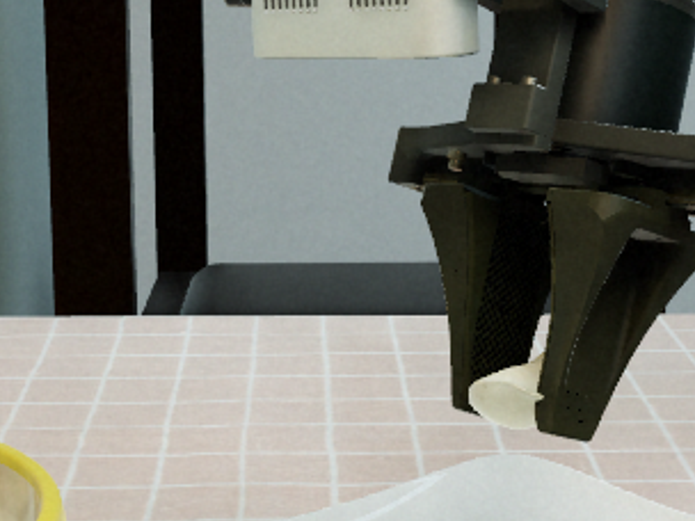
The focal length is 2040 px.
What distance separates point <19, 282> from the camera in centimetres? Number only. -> 234.3
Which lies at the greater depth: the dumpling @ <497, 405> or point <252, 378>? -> point <252, 378>
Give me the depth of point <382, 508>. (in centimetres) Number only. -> 80.5
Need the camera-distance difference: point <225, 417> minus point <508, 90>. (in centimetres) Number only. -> 38.9
